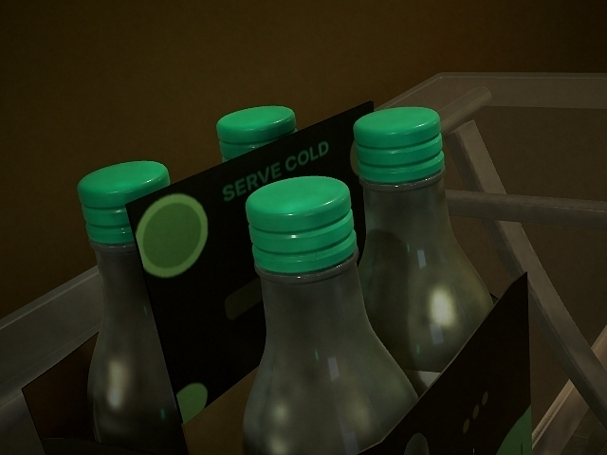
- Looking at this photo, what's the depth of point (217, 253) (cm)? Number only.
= 25.4
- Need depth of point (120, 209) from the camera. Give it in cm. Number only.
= 25.1
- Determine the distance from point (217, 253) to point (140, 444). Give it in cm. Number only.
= 5.9
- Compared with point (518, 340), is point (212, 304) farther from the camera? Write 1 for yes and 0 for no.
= 0
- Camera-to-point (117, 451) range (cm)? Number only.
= 25.8
